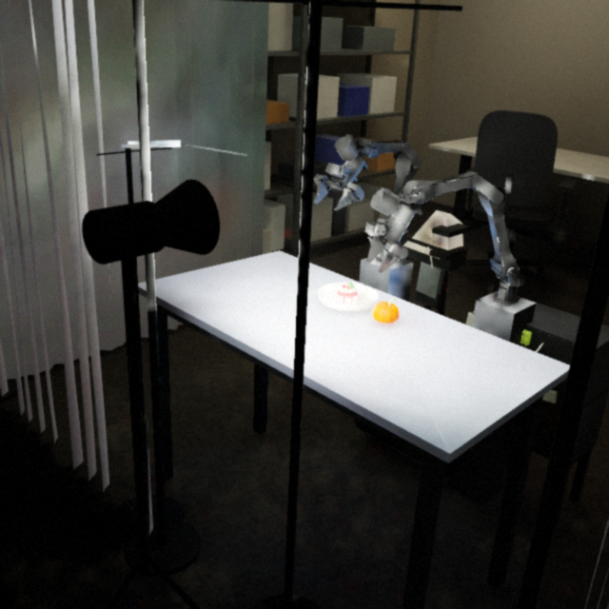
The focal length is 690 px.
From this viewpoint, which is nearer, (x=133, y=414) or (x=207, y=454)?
(x=133, y=414)

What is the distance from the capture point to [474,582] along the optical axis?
2.12m

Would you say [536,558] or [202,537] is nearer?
[536,558]

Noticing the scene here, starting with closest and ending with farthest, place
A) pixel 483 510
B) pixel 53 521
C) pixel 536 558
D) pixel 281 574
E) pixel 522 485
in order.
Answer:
pixel 536 558
pixel 522 485
pixel 281 574
pixel 53 521
pixel 483 510

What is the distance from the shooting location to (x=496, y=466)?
245.9cm

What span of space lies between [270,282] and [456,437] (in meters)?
0.99

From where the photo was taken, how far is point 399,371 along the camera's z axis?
178.0cm

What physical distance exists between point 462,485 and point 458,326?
747mm

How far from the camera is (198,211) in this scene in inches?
57.57

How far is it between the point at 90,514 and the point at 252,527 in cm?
55.0

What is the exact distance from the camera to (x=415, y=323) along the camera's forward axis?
2066 mm

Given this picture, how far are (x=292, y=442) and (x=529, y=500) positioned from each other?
1.25 m

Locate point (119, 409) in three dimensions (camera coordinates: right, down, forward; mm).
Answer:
(-788, 447, 2933)

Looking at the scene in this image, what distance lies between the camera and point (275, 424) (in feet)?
9.45

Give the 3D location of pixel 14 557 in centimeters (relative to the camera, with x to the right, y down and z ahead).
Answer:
(-89.7, 78.2, 213.5)

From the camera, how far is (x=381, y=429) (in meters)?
1.65

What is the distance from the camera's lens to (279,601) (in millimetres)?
1995
